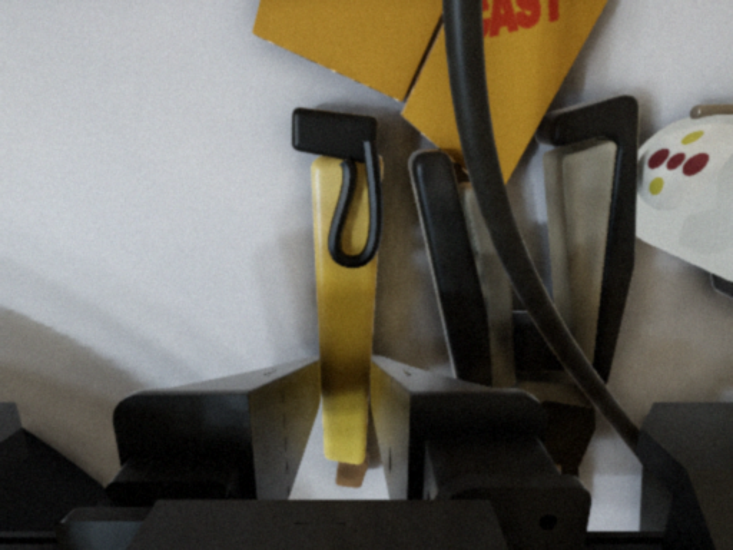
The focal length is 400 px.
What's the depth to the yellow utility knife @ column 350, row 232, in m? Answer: 0.124
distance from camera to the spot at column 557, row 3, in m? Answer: 0.104
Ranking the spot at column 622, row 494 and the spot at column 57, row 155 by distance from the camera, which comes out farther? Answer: spot at column 622, row 494
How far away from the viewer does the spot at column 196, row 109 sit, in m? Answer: 0.124
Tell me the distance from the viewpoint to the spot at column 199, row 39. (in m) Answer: 0.117
